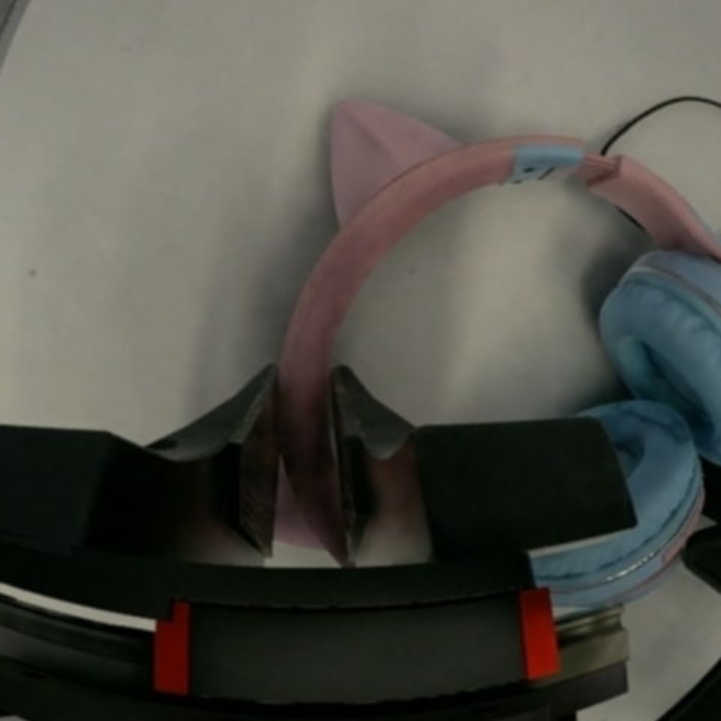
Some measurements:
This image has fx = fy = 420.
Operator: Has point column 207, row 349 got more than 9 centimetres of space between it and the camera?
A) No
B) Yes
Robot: B) Yes
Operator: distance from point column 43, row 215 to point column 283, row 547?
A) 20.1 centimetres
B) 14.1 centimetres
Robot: A) 20.1 centimetres
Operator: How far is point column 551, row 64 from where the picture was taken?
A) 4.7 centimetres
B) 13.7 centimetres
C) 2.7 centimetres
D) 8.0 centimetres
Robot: B) 13.7 centimetres
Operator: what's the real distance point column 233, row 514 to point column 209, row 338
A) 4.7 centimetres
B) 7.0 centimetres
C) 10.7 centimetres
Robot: C) 10.7 centimetres
